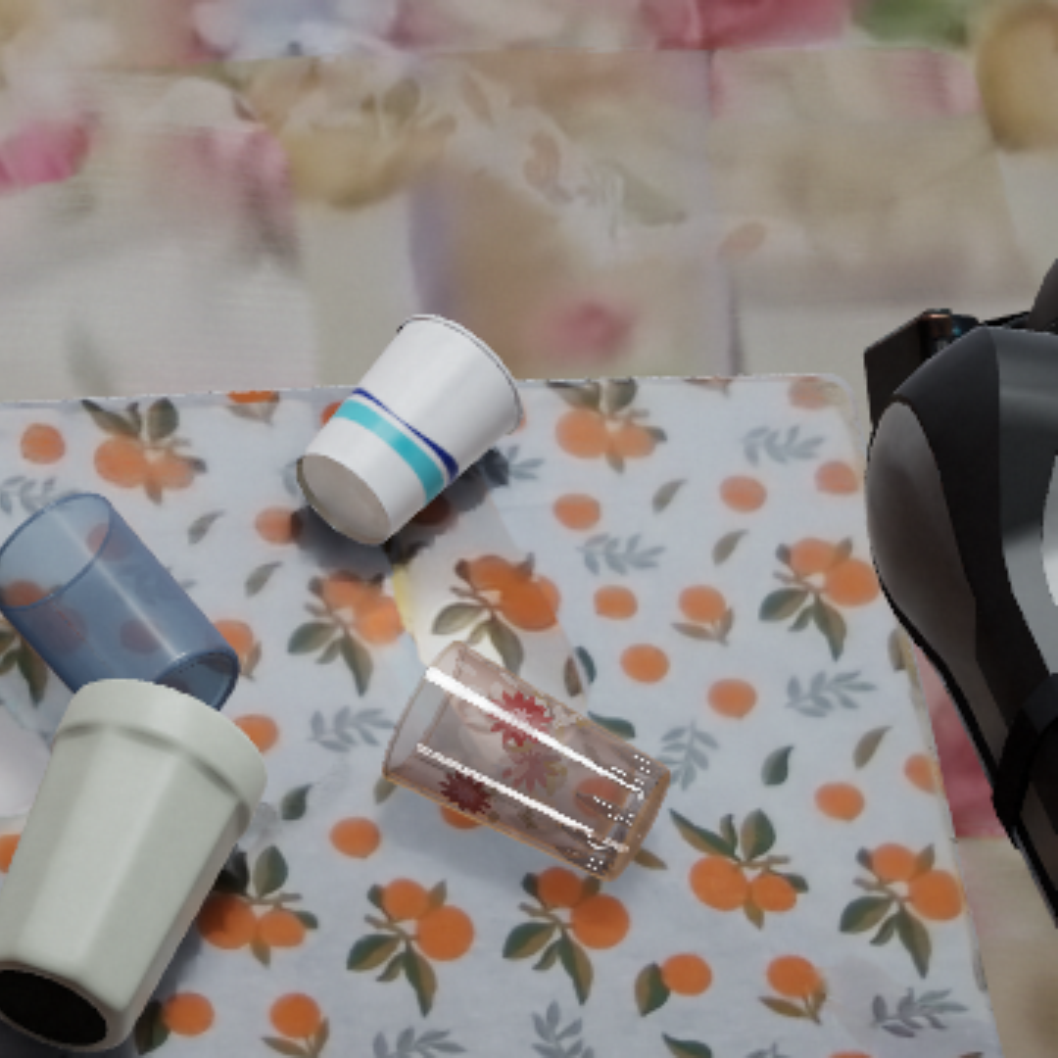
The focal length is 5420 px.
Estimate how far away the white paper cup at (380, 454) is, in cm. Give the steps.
True size ≈ 10.4 cm
Endpoints: (320, 515), (487, 348)
Apparent size = √((487 - 320)² + (515 - 348)²) = 236 px
Distance = focal length · true size / apparent size = 5420 · 10.4 / 236 = 238.8 cm
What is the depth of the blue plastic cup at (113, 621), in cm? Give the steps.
True size ≈ 6.4 cm
Endpoints: (55, 674), (169, 573)
Apparent size = √((169 - 55)² + (674 - 573)²) = 152 px
Distance = focal length · true size / apparent size = 5420 · 6.4 / 152 = 228.2 cm
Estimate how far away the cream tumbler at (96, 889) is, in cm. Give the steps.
True size ≈ 15.3 cm
Endpoints: (25, 1033), (193, 696)
Apparent size = √((193 - 25)² + (1033 - 696)²) = 377 px
Distance = focal length · true size / apparent size = 5420 · 15.3 / 377 = 220.0 cm
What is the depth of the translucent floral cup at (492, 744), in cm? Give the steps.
True size ≈ 11.5 cm
Endpoints: (407, 702), (652, 824)
Apparent size = √((652 - 407)² + (824 - 702)²) = 274 px
Distance = focal length · true size / apparent size = 5420 · 11.5 / 274 = 227.5 cm
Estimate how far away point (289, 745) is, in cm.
230.3
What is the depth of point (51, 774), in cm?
221.1
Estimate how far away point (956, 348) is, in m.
1.596
